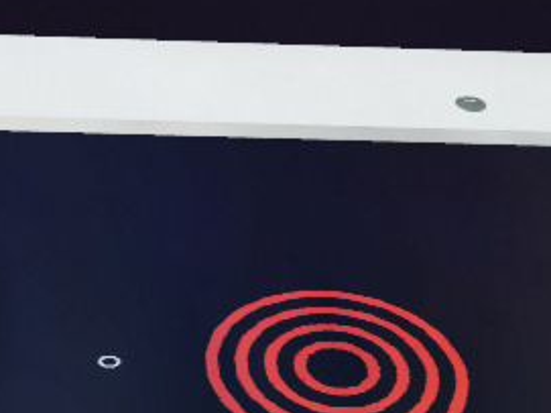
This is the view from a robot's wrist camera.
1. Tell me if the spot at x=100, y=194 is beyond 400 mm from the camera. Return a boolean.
False
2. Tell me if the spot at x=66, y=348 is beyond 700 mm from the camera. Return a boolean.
False
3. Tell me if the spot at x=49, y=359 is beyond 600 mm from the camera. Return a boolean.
False
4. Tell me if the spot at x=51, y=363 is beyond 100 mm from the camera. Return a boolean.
True
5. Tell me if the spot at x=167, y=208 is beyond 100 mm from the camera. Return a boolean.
True
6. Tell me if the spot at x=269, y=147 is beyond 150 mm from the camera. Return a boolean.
True
